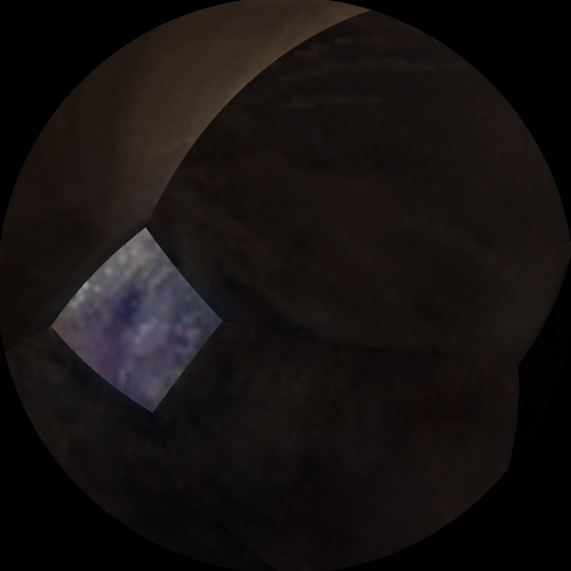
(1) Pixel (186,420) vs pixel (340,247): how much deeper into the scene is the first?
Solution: 14.6 centimeters
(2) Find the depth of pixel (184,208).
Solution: 28.1 centimeters
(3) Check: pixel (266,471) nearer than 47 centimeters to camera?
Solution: yes
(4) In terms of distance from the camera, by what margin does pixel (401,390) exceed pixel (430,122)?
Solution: 13.6 centimeters
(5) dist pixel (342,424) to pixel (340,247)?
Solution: 22.8 centimeters
